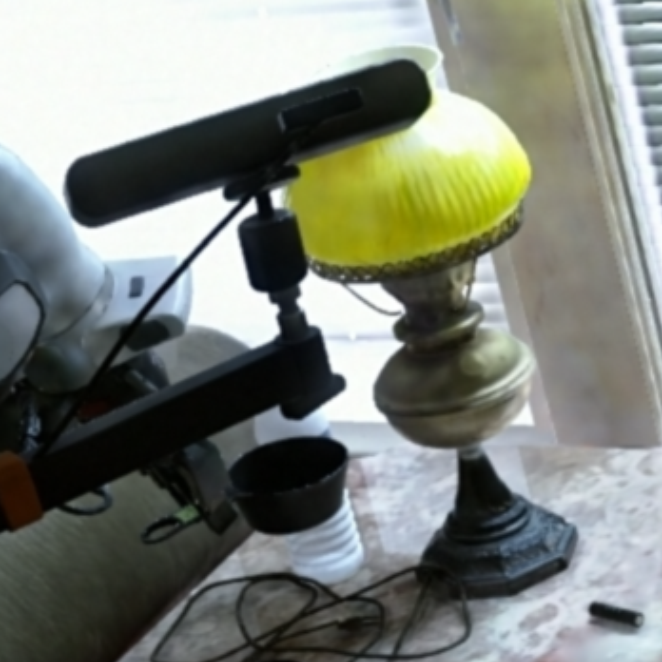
<question>What depth would a depth sensor at the camera report for the yellow shade table lamp @ (442, 381)? Reply in plain English.</question>
<answer>It's roughly 2.54 metres from the lens.</answer>
<question>In terms of distance from the camera, by what margin does pixel (493, 516) exceed pixel (290, 527)? Reply in plain English.</question>
<answer>0.37 metres farther.</answer>
<question>Given pixel (61, 263) and pixel (172, 619), return the one closer to the camera. Reply in plain English.</question>
<answer>That would be pixel (61, 263).</answer>
<question>does the camera sit more than 5.2 metres from the electrical cord @ (295, 579)</question>
<answer>No</answer>
<question>How far into the scene is pixel (451, 436), counting from the camera? Reply in plain English.</question>
<answer>About 2.55 metres from the camera.</answer>
<question>camera to pixel (402, 505) distance pls
Reply in plain English.</question>
<answer>It's roughly 2.80 metres from the lens.</answer>
<question>how far is the yellow shade table lamp @ (442, 381) from the electrical cord @ (295, 579) in real life
Reply in plain English.</question>
<answer>The distance is about 0.26 metres.</answer>
